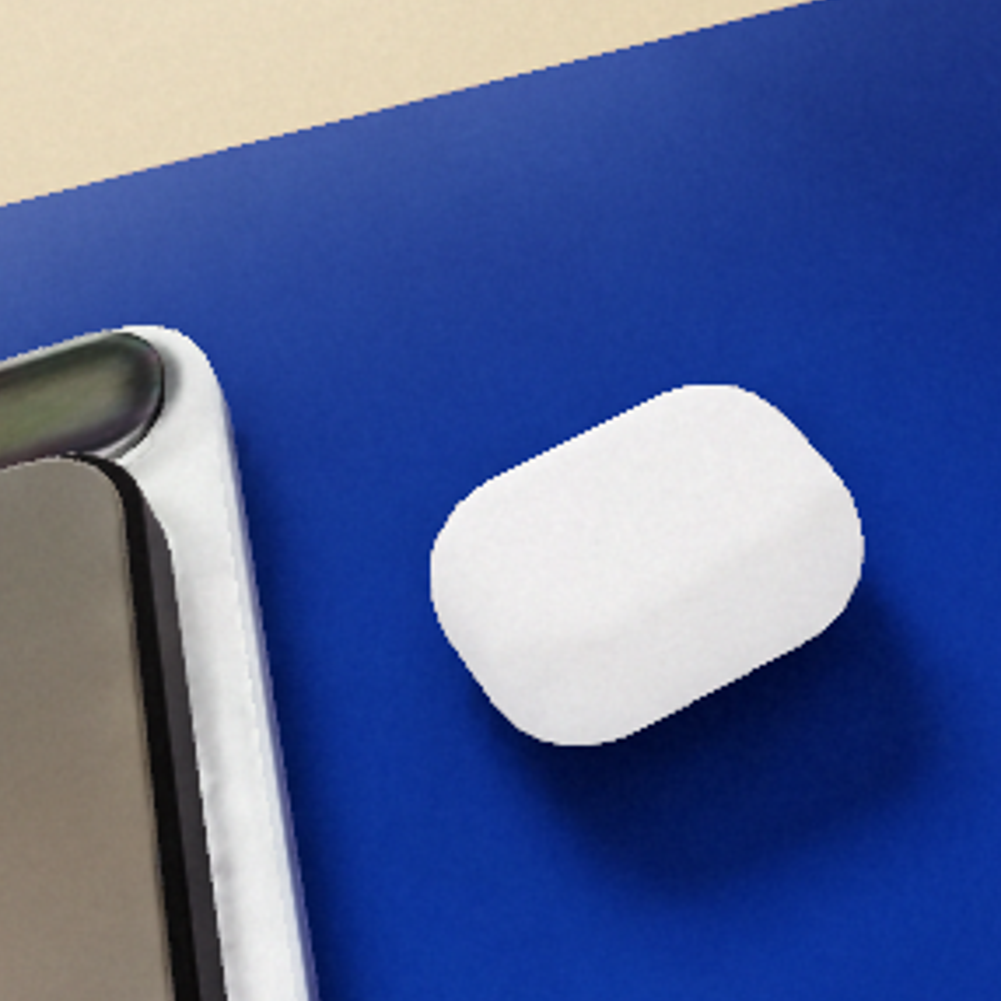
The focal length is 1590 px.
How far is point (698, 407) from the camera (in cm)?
24.0
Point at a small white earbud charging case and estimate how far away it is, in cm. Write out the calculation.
Pixel: (691, 484)
Edges: (462, 658), (829, 469)
Size in pixels = sqrt((829 - 462)**2 + (658 - 469)**2) = 413 px
Actual size ~ 5.9 cm
Distance = focal length * actual size / size in pixels = 1590 * 5.9 / 413 = 22.7 cm
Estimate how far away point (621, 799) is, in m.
0.23
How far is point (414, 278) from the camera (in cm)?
31.0
